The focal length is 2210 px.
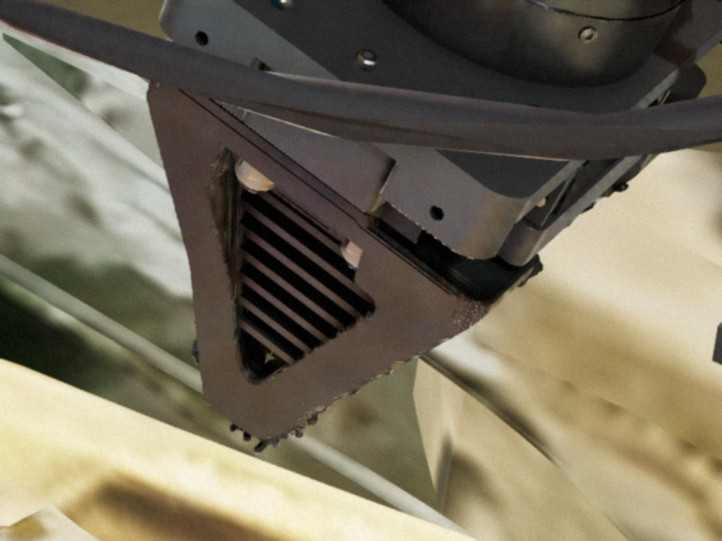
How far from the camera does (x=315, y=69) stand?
1.065 feet

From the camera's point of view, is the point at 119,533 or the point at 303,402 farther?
the point at 119,533

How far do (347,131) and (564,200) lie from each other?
0.077 meters

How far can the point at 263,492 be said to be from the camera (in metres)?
0.433

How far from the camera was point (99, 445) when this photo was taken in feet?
1.485

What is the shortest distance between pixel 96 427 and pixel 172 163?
9.9 centimetres

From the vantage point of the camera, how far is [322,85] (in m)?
0.280

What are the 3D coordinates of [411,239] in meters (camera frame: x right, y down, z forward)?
(0.008, -0.005, 0.344)

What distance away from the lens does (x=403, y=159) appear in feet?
1.061

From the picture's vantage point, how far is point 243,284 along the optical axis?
388 mm

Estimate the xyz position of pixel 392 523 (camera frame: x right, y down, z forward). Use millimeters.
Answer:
(6, 48, 419)

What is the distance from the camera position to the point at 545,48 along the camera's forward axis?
1.107 feet

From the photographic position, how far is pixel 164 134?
36.3 cm

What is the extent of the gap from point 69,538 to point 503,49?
6.63 inches

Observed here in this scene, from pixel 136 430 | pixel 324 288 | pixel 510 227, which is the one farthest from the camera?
pixel 136 430

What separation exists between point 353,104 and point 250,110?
0.014 m

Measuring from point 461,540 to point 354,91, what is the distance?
15.6 cm

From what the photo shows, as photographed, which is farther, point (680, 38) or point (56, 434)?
point (56, 434)

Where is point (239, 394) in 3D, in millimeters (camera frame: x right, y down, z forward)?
(-22, 22, 400)

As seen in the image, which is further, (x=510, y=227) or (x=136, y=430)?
(x=136, y=430)

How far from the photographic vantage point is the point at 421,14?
13.33 inches

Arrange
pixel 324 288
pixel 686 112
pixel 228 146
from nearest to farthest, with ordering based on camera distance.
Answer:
pixel 686 112
pixel 228 146
pixel 324 288

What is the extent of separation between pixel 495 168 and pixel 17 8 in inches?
2.90
